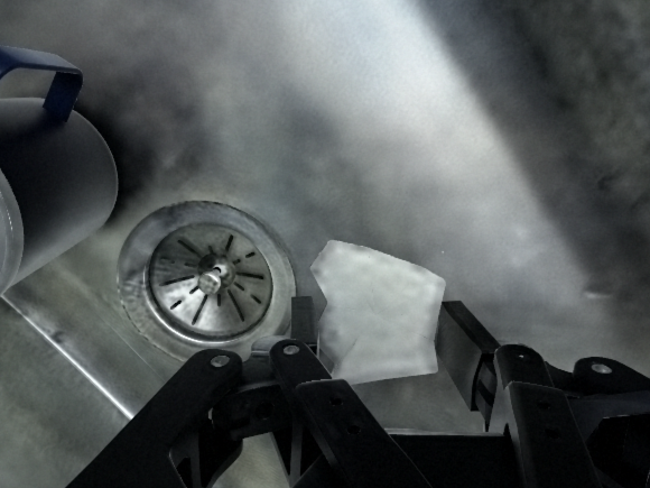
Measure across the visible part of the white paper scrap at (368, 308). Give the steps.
Physical size ≈ 4.3 cm
Endpoints: (320, 314), (441, 301)
Size in the image = sqrt((441 - 320)^2 + (314 - 301)^2) = 122 px
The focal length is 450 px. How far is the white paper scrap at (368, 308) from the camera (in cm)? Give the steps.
Distance from the camera = focal length * physical size / size in the image = 450 * 4.3 / 122 = 15.9 cm
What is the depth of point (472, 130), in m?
0.255
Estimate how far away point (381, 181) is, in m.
0.268
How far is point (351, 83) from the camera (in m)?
0.251
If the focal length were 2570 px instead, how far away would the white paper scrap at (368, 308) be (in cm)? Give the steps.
Distance from the camera = focal length * physical size / size in the image = 2570 * 4.3 / 122 = 90.6 cm
